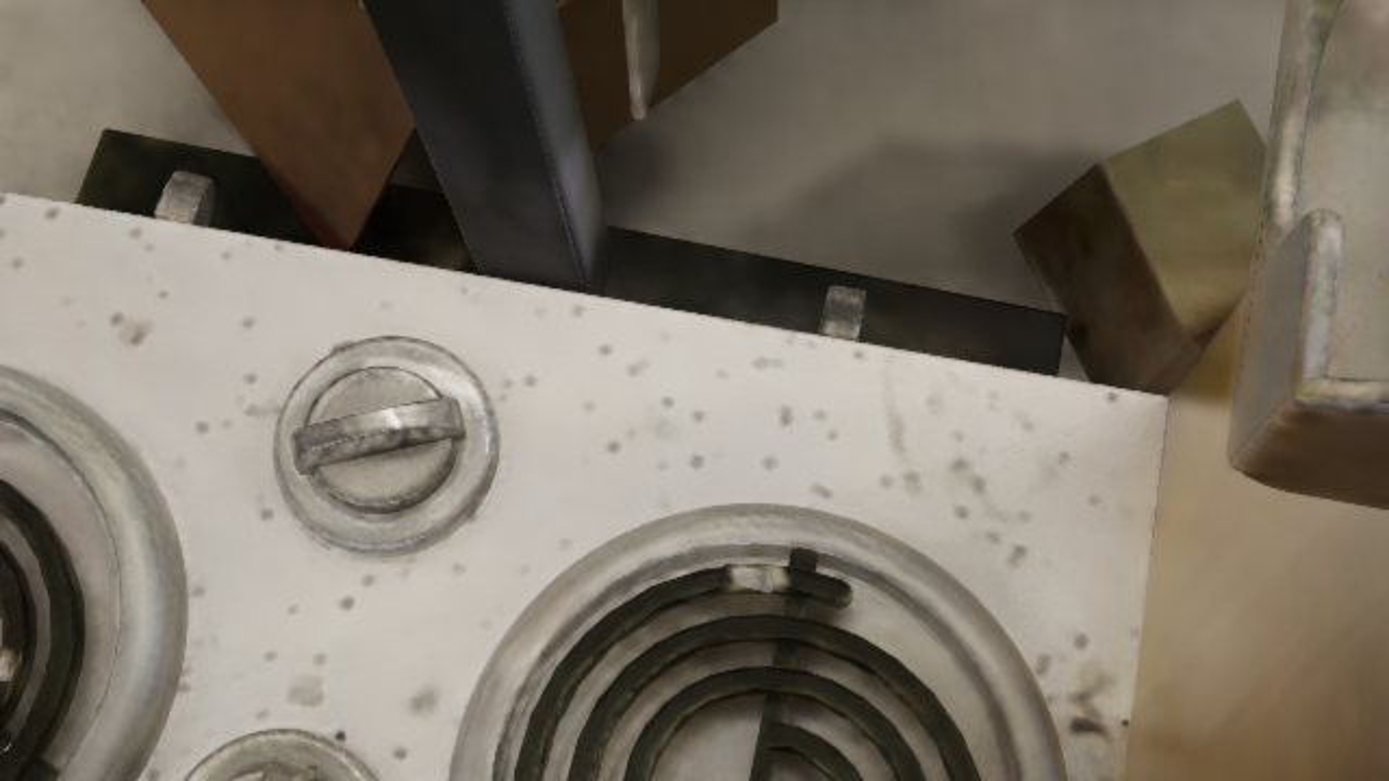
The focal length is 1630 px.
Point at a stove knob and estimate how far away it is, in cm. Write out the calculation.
Location: (374, 445)
Edge pixels: (336, 503), (420, 377)
Span in pixels = √((420 − 336)² + (503 − 377)²) = 151 px
Physical span ≈ 3.5 cm
Distance = focal length × physical span / span in pixels = 1630 × 3.5 / 151 = 37.8 cm
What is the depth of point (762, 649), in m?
0.363
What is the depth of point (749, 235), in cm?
100.6
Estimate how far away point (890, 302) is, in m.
0.935
